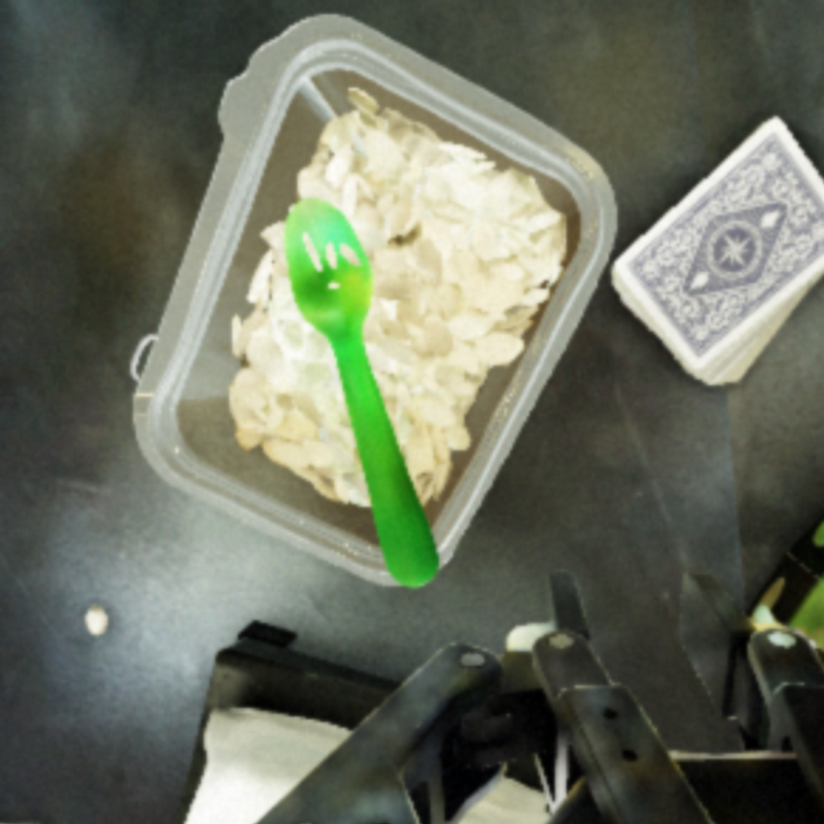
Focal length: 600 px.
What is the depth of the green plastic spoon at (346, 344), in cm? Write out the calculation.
Real size ~ 15.7 cm
Edge pixels: (312, 198), (403, 585)
Apparent size = sqrt((403 - 312)**2 + (585 - 198)**2) = 398 px
Distance from the camera = focal length * real size / apparent size = 600 * 15.7 / 398 = 23.7 cm
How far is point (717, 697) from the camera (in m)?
0.139
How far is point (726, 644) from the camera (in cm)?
13.4
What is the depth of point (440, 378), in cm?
25.3
